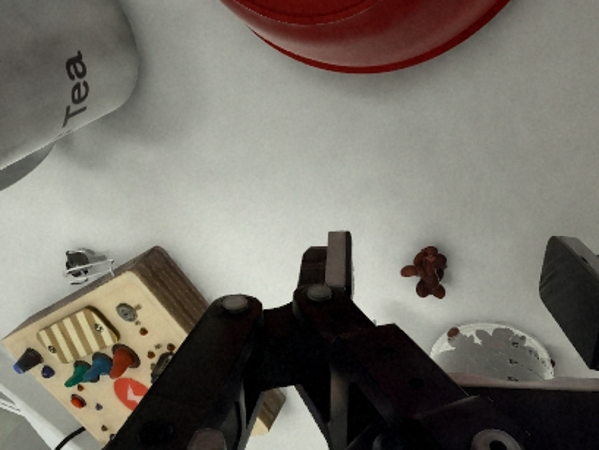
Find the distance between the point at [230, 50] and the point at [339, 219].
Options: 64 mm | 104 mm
104 mm
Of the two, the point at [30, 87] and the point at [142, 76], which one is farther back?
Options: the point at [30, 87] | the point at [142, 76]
the point at [142, 76]
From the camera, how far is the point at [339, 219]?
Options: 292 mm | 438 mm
292 mm
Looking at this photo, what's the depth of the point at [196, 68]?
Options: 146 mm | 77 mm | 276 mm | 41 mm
276 mm
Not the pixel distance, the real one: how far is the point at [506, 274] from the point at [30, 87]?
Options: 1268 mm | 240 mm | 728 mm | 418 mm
240 mm
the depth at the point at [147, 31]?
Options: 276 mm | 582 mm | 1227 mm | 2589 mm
276 mm
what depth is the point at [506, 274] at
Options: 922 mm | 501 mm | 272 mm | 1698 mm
272 mm
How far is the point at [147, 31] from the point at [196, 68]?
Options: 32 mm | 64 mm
32 mm
